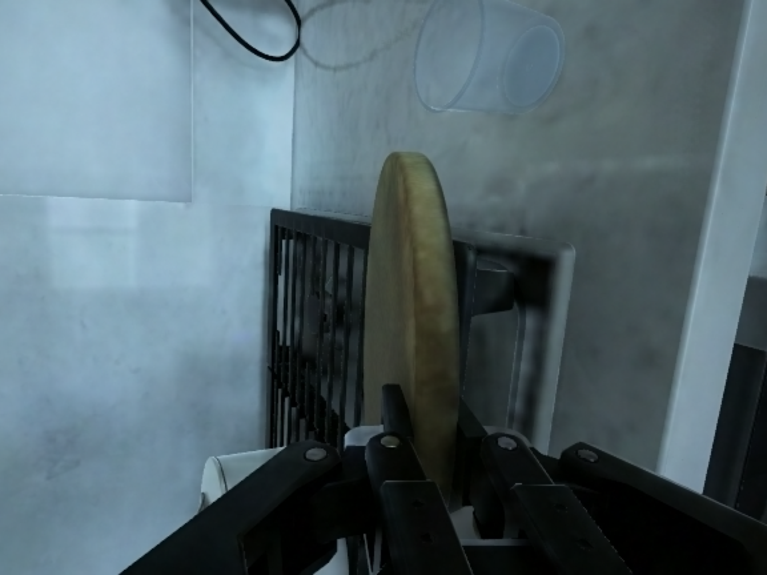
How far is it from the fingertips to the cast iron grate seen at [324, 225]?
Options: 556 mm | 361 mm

361 mm

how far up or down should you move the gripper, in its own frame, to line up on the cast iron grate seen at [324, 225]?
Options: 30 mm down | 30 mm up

30 mm up

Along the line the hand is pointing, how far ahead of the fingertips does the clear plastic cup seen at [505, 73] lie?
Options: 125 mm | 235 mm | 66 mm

125 mm

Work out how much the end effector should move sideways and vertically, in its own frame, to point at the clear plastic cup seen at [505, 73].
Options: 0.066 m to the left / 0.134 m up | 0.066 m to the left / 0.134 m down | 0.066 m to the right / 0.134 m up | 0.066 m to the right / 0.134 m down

0.066 m to the right / 0.134 m up

